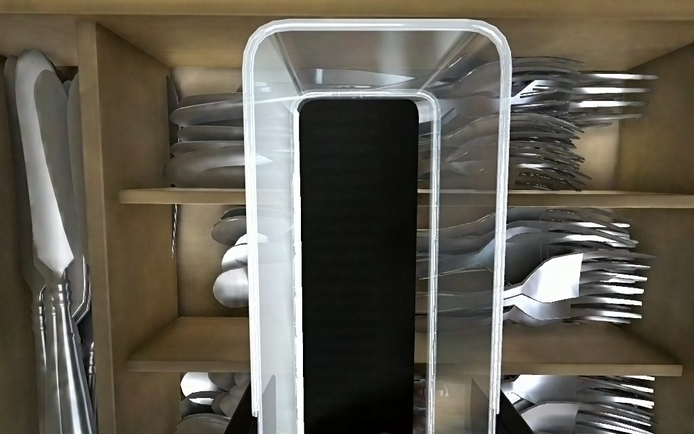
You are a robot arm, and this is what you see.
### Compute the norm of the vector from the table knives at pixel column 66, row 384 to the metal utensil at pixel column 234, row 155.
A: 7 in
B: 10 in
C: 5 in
C

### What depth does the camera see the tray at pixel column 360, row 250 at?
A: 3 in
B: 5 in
B

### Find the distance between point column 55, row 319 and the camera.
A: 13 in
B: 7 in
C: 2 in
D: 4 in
B

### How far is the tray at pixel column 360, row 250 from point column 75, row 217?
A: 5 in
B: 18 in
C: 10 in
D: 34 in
A

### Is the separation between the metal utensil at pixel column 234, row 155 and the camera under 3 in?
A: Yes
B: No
B

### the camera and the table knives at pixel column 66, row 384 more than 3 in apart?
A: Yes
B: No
A

